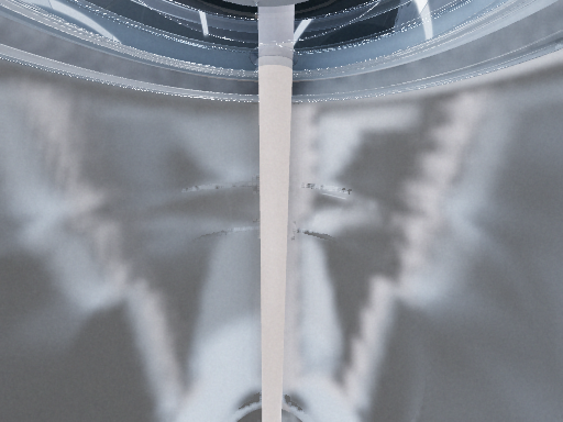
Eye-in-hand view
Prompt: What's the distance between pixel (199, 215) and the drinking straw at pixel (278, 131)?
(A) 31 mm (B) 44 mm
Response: (B)

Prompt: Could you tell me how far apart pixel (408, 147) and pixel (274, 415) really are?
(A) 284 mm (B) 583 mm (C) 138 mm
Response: (C)

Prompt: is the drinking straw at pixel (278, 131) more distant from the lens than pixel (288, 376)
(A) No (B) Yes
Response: (A)

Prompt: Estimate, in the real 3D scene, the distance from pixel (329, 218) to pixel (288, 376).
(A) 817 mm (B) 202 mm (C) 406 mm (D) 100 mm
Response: (D)

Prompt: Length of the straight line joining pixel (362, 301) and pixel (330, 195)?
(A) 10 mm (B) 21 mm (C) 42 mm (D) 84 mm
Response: (C)

